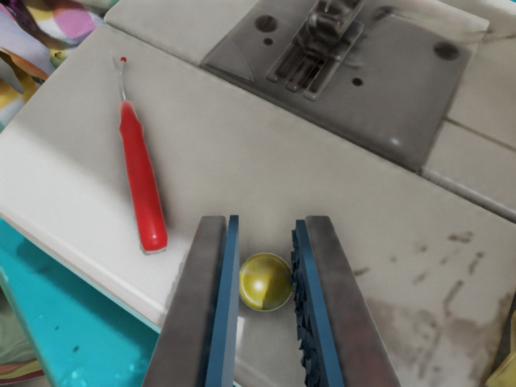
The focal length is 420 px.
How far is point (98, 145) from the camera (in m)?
0.143
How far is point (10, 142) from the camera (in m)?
0.146
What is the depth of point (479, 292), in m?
0.117
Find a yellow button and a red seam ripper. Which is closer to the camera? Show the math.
Yellow button: pixel (272, 289), depth ≈ 10.5 cm
Red seam ripper: pixel (138, 166), depth ≈ 13.0 cm
Depths: 10.5 < 13.0
Answer: yellow button
